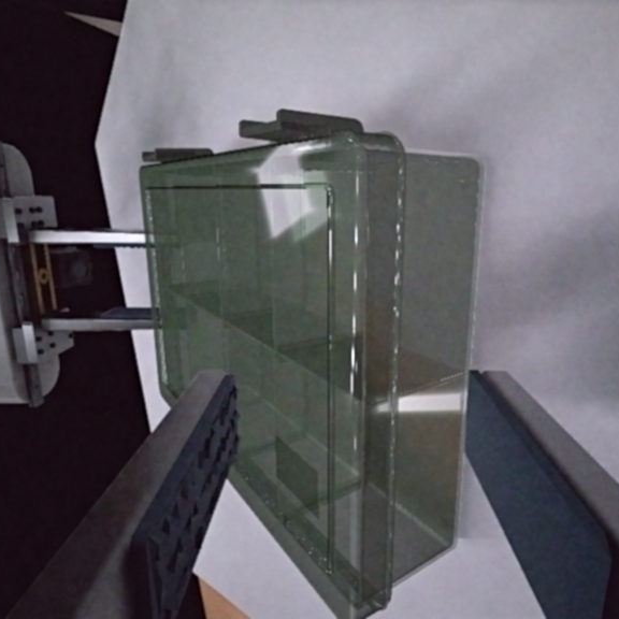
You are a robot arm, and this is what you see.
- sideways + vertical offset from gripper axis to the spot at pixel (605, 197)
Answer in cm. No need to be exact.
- right 6 centimeters / up 5 centimeters
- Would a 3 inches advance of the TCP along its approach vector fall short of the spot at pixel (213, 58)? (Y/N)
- Y
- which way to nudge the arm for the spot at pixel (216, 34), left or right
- left
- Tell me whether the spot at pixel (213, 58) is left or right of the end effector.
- left
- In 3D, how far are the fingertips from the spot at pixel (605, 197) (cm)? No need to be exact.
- around 8 centimeters
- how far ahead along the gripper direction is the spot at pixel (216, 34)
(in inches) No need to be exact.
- around 8 inches
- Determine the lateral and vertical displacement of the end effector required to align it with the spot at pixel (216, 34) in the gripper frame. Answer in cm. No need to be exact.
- left 7 centimeters / up 13 centimeters
